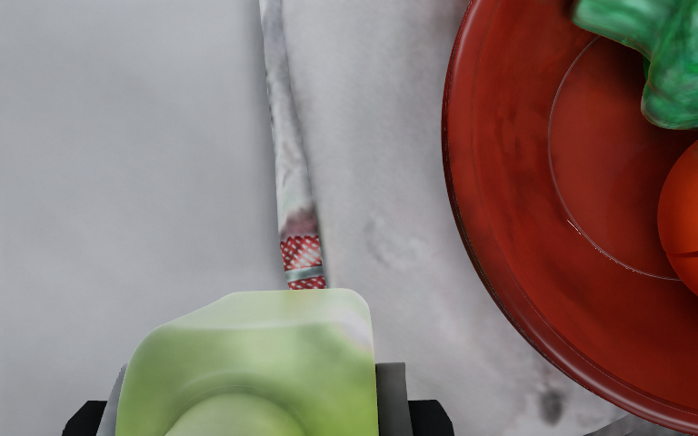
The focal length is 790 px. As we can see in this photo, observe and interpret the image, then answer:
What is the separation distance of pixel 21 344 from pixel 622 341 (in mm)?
196

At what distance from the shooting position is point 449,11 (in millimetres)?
257

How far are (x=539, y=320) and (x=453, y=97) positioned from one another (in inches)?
2.37

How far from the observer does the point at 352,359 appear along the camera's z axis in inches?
4.65

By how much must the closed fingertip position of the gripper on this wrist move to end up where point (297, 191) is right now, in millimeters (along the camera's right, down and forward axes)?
(-2, -40, 107)

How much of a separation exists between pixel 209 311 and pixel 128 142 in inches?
5.54

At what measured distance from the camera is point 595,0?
0.737 feet

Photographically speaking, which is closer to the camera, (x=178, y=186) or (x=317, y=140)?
(x=317, y=140)

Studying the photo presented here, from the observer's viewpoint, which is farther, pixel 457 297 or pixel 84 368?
pixel 84 368

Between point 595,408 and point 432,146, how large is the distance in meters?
0.10

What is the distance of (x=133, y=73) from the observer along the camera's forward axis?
27.2 centimetres

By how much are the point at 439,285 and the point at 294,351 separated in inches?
5.56

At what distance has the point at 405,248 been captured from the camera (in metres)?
0.25

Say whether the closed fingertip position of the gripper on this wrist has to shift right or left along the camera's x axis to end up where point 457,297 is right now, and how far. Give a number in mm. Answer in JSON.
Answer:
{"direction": "right", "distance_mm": 49}

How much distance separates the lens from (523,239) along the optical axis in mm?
233

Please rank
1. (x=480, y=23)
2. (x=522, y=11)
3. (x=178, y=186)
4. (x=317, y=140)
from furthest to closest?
1. (x=178, y=186)
2. (x=317, y=140)
3. (x=522, y=11)
4. (x=480, y=23)

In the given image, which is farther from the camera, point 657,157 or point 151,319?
point 151,319

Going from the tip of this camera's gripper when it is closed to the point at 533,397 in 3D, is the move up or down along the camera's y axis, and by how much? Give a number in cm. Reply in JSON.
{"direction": "down", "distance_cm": 2.5}

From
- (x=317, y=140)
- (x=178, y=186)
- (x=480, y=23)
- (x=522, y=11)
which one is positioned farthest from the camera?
(x=178, y=186)

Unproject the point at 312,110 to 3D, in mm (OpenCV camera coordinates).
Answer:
(-11, -33, 246)

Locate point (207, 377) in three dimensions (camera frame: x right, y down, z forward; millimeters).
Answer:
(-19, 22, 109)

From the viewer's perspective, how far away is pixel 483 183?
21.0 centimetres

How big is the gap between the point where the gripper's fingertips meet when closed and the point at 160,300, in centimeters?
14.0

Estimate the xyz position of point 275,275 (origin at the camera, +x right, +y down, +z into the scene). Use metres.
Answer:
(-0.025, 0.020, 0.271)

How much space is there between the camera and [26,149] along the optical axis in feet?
0.89

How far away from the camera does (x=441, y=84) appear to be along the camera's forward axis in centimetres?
25.8

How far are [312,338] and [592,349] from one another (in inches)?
4.67
